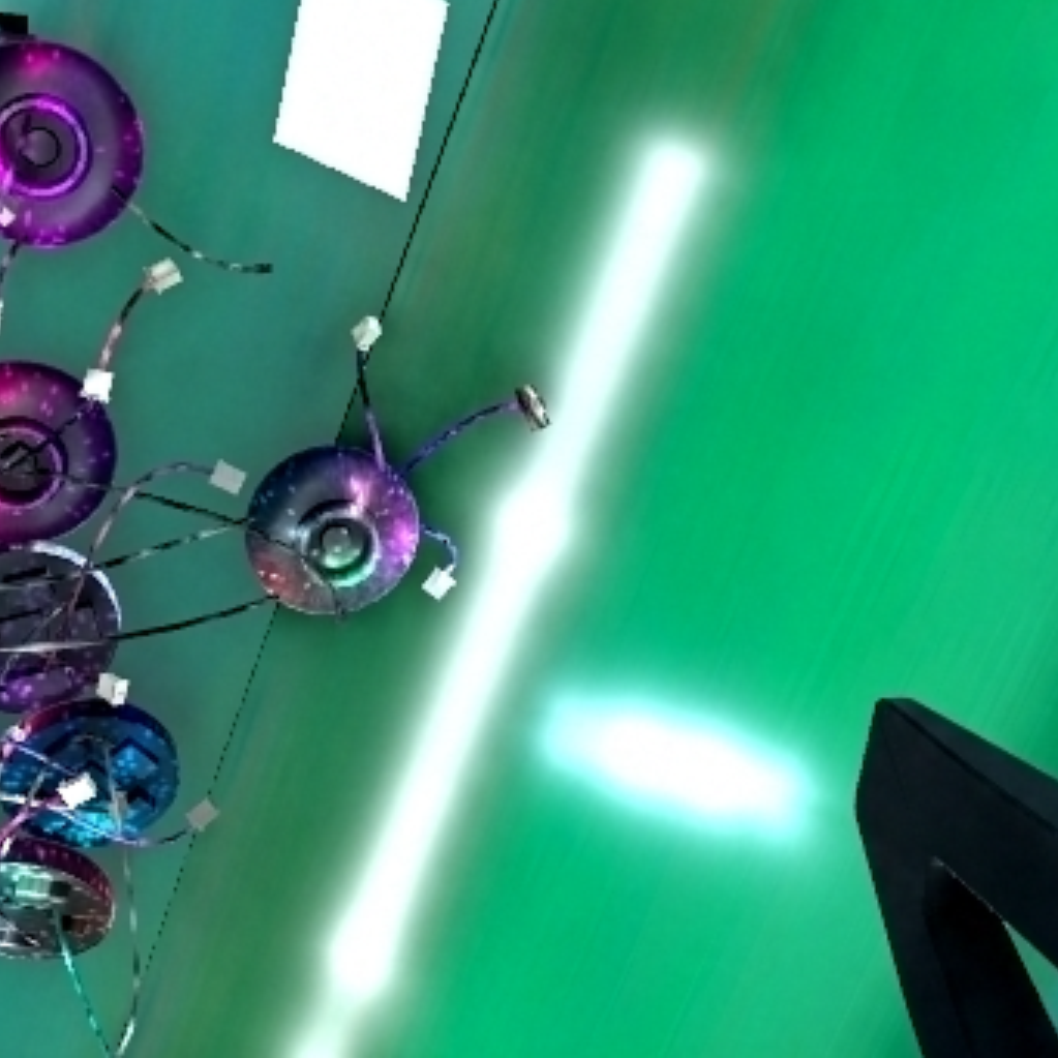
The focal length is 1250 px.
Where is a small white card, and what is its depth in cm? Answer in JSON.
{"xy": [345, 79], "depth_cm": 28.0}
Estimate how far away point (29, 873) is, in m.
0.29
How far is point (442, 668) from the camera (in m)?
0.33
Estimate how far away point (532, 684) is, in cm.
33.7
